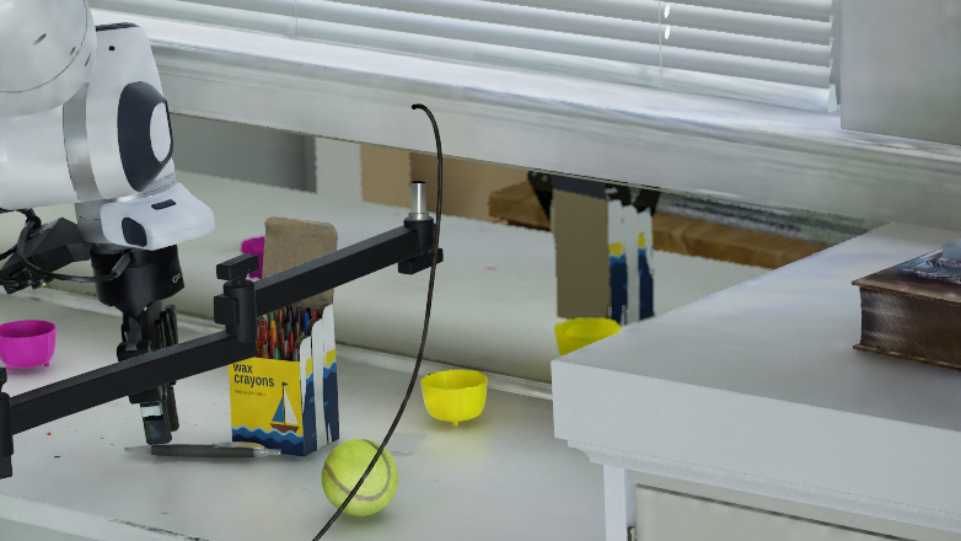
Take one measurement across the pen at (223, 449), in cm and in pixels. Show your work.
Real size ≈ 13.7 cm
Opposite edges: (124, 449), (281, 449)
Size in the image = 281 - 124 = 157 px
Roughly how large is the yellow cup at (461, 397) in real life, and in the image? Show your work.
Real size ≈ 5.4 cm
Opposite edges: (422, 397), (485, 397)
Size in the image = 485 - 422 = 63 px
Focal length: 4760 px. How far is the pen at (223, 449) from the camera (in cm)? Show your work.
Distance = focal length · real size / size in the image = 4760 · 13.7 / 157 = 415.4 cm
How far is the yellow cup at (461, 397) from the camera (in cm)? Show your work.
Distance = focal length · real size / size in the image = 4760 · 5.4 / 63 = 408.0 cm
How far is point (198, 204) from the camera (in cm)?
394.3
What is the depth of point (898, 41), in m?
3.81
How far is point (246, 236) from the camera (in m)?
4.36
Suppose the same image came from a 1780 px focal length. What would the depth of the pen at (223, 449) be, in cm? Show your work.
Distance = focal length · real size / size in the image = 1780 · 13.7 / 157 = 155.3 cm
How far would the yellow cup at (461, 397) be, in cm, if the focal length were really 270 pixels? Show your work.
Distance = focal length · real size / size in the image = 270 · 5.4 / 63 = 23.1 cm
